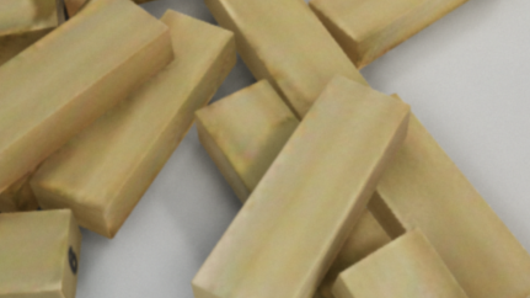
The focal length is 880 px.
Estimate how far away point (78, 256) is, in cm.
16.3
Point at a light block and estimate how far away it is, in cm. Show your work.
Location: (37, 99)
Edges: (17, 54), (77, 133)
Size in pixels = √((77 - 17)² + (133 - 54)²) = 99 px
Actual size ≈ 1.9 cm
Depth = focal length × actual size / size in pixels = 880 × 1.9 / 99 = 16.9 cm
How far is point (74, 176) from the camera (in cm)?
16.4
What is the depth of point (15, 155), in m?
0.16
